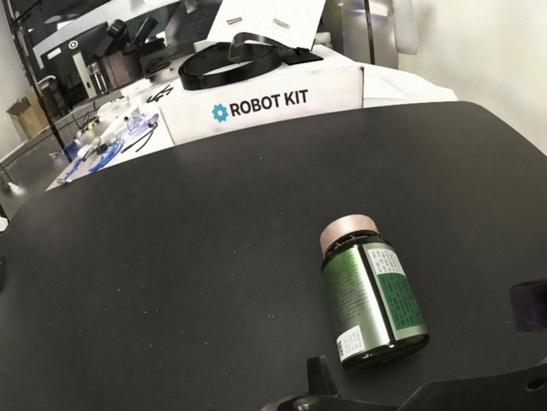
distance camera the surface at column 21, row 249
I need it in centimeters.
35.4
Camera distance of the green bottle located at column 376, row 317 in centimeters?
13.7
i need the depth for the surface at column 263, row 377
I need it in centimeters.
17.4
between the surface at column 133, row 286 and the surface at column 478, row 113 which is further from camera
surface at column 478, row 113
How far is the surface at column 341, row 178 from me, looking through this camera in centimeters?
33.2
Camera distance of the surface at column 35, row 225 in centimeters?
40.5
